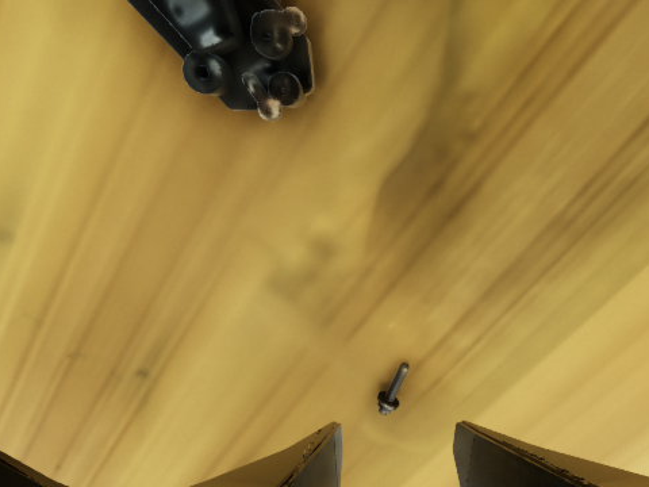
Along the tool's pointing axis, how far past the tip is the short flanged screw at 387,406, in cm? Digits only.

4.1

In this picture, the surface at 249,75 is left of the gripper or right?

left

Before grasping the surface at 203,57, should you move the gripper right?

No.

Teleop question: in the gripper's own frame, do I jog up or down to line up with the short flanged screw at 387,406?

down

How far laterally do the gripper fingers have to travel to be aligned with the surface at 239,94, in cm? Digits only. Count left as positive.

4.7

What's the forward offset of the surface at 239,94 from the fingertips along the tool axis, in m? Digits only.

0.039

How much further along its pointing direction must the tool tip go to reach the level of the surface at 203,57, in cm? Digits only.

3.2

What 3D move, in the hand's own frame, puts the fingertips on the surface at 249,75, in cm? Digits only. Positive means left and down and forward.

[4.2, -9.0, 3.5]

